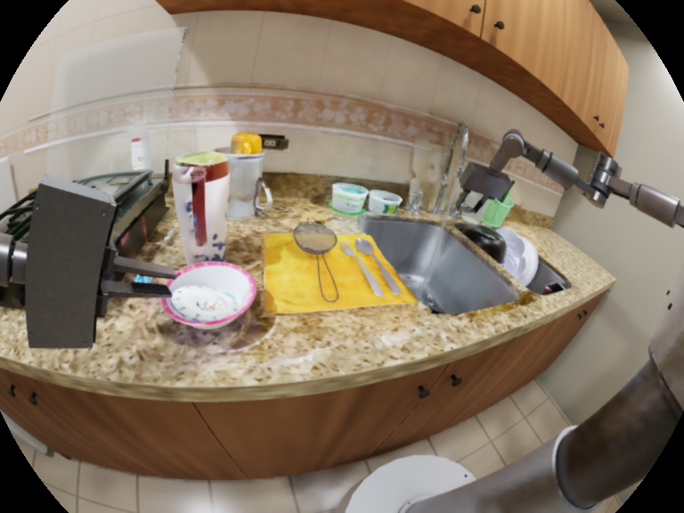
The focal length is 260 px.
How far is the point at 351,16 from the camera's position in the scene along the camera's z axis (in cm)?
50.1

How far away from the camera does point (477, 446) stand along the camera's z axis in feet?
3.029

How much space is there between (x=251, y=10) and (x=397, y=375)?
0.954 metres

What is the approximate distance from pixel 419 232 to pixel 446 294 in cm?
24.3

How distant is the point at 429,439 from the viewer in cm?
97.1

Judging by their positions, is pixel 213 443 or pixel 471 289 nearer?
pixel 213 443

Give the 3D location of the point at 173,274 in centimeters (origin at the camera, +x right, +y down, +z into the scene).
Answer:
(-20.1, 2.2, 26.2)

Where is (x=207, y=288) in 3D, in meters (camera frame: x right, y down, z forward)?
(-0.213, 0.050, 0.372)

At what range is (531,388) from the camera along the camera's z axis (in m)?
1.237

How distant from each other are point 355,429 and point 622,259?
1581mm

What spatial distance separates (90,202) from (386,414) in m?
0.629

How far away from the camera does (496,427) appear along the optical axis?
101.1 centimetres

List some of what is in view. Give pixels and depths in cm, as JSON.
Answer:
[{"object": "small grey mesh strainer", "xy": [307, 236], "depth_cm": 56.8}, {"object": "pink rimmed bowl", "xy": [247, 290], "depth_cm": 36.3}, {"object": "white tub", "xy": [390, 207], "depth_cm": 80.8}, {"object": "chrome tap", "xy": [440, 198], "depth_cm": 89.6}]

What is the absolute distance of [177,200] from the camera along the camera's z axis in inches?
13.53

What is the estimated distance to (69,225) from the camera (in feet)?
0.428

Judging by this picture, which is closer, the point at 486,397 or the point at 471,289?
the point at 471,289

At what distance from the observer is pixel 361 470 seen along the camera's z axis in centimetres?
82.1
